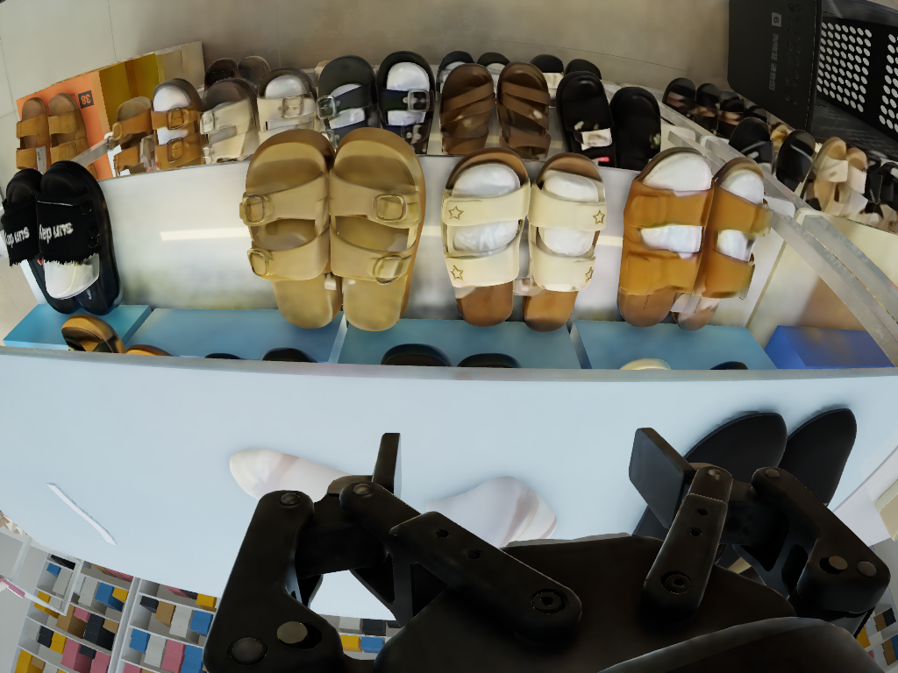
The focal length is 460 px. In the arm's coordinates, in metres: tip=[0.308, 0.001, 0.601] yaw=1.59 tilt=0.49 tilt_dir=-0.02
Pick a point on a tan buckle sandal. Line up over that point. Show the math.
Tan buckle sandal: at (380, 173)
Going straight down, the gripper lands at: (465, 94)
Error right in the picture: about -0.097 m
Error up in the picture: about -0.029 m
Picture right, in the arm's axes = (cos(yaw), sin(yaw)) = (cos(1.59), sin(1.59)) = (-0.019, 1.000)
Picture up, in the arm's axes = (-sin(yaw), cos(yaw)) = (-1.000, -0.019)
Move = error right * picture right + error up * picture up = -0.097 * (-0.019, 1.000) + (-0.029) * (-1.000, -0.019) = (0.031, -0.096) m
Goal = tip + move = (0.308, 0.001) + (0.031, -0.096) = (0.339, -0.095) m
Length of the move = sqrt(0.031^2 + (-0.096)^2) = 0.101 m
Already lined up (within 0.02 m)? 0.101 >= 0.02, so no
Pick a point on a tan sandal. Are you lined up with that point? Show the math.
Tan sandal: at (299, 237)
Going straight down, the gripper lands at: (465, 94)
Error right in the picture: about -0.194 m
Error up in the picture: about -0.105 m
Picture right, in the arm's axes = (cos(yaw), sin(yaw)) = (cos(1.59), sin(1.59)) = (-0.019, 1.000)
Picture up, in the arm's axes = (-sin(yaw), cos(yaw)) = (-1.000, -0.019)
Move = error right * picture right + error up * picture up = -0.194 * (-0.019, 1.000) + (-0.105) * (-1.000, -0.019) = (0.109, -0.192) m
Goal = tip + move = (0.308, 0.001) + (0.109, -0.192) = (0.417, -0.191) m
Length of the move = sqrt(0.109^2 + (-0.192)^2) = 0.221 m
Lined up (within 0.02 m)? 0.221 >= 0.02, so no
